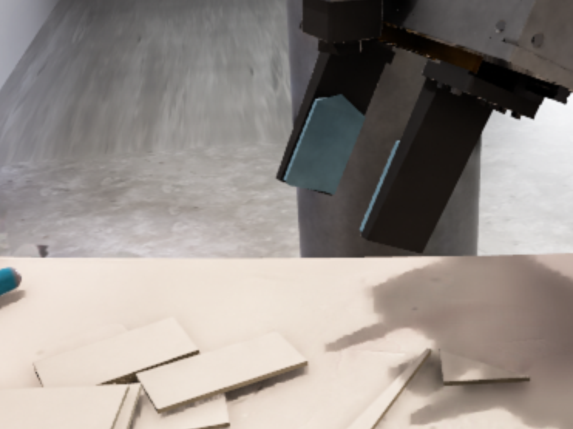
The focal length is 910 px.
Operator: How far away from the viewer does the off-white rectangular board at 254,354 sit in inches? Answer in a sentence.
Robot: The off-white rectangular board at 254,354 sits about 16.9 in away.
Operator: Guess how far the surface at 289,323 is from the lens. Answer in inches. Answer in a sentence.
Robot: The camera is 18.1 in from the surface at 289,323.
Operator: Checking: how far is the surface at 204,386 from my camera right now in inches? Tell me briefly.
Robot: Approximately 16.0 in.
Operator: For this photo, is the surface at 57,426 or the surface at 40,264 closer to the camera? Answer in a sentence.
Robot: The surface at 57,426 is nearer.
Operator: Is the surface at 70,406 more than 10 in from where the picture was taken?
Robot: yes
Operator: Estimate the real-world distance between the surface at 70,406 and the off-white rectangular board at 254,354. Answer in inches. Tell me briefly.
Robot: Straight line: 3.4 in.
